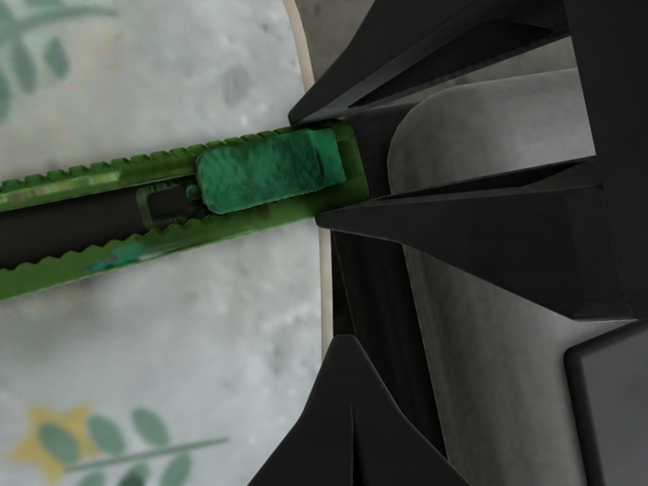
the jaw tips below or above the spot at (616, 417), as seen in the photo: above
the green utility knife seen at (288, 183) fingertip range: 4.3 centimetres
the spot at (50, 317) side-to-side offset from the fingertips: left: 7.3 centimetres
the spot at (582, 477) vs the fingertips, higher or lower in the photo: lower
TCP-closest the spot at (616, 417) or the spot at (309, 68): the spot at (309, 68)
